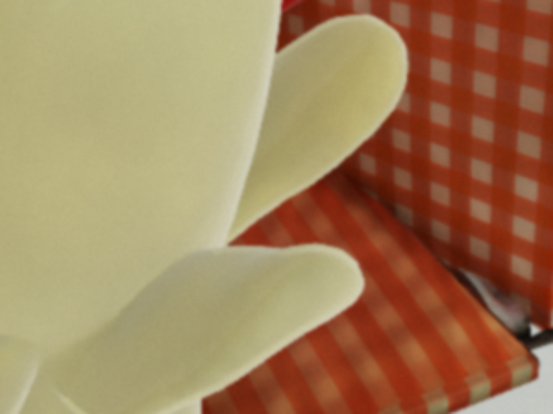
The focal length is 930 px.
(1) How far from the camera would you say point (306, 407) is? A rough figure will do. Write numbers in words.
Solution: Twenty centimetres
(2) What's the z-distance of point (489, 154) from the camera? A rough figure will do. Write numbers in words.
Solution: Twenty-one centimetres
(3) please estimate depth for the banana plush toy located at (180, 109)
A rough figure will do. Write numbers in words.
Solution: Eleven centimetres
(4) Range to point (503, 12)? A rough figure will do. Write numbers in words.
Solution: Nineteen centimetres
(5) does the camera sit more than 9.2 centimetres from point (535, 365)
Write 1 for yes and 0 for no.
Solution: 1
(6) For this image, determine the depth of point (365, 337). A rough figure will do. Write numbers in words.
Solution: Twenty-one centimetres
(7) Compute the depth of point (405, 339) in camera coordinates. A rough figure will do. Write numbers in words.
Solution: Twenty-one centimetres
(8) For this image, determine the depth of point (361, 407). A rough figure will do. Write numbers in words.
Solution: Twenty centimetres
